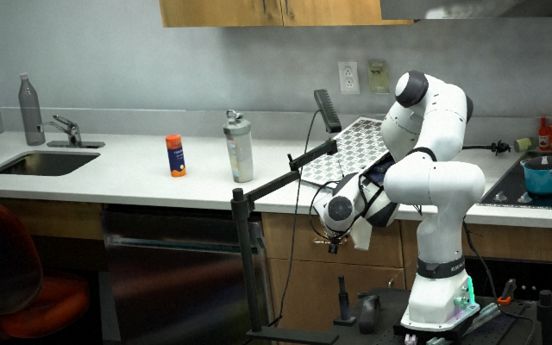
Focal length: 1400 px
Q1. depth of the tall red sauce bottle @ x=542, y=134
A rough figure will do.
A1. ~4.5 m

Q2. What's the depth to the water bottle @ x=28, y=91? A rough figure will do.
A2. ~5.2 m

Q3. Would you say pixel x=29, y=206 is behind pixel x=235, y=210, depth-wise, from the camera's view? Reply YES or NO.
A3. YES

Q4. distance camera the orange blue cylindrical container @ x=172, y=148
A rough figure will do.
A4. ~4.6 m

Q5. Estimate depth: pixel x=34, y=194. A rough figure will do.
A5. ~4.7 m

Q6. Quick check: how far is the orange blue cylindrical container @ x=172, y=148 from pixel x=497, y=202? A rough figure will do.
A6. ~1.2 m

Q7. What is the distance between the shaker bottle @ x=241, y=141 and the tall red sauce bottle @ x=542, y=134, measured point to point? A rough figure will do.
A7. ~1.0 m

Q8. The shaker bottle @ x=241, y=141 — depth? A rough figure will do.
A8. ~4.5 m

